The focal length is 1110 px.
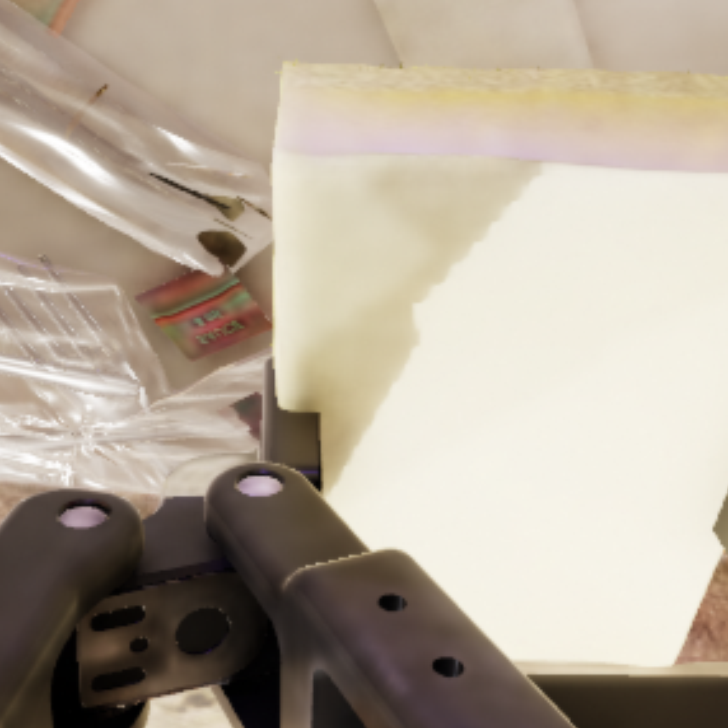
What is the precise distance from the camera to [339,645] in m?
0.091

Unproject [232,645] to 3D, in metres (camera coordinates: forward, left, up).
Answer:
(0.119, 0.014, -0.030)

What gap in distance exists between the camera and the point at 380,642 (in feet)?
0.292

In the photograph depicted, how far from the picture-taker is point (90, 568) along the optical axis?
105 mm

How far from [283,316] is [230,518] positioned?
28 millimetres

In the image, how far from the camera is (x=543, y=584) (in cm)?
17.4

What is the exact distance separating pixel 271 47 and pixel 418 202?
0.546ft

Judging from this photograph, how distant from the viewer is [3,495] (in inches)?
9.19

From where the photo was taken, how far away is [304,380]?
139mm

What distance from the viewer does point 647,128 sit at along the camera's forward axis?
125 mm

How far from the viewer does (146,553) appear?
117mm

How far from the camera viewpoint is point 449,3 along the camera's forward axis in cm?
26.4

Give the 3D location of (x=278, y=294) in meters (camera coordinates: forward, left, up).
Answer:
(0.130, 0.010, 0.008)

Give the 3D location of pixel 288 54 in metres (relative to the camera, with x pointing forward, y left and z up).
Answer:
(0.275, 0.019, 0.077)
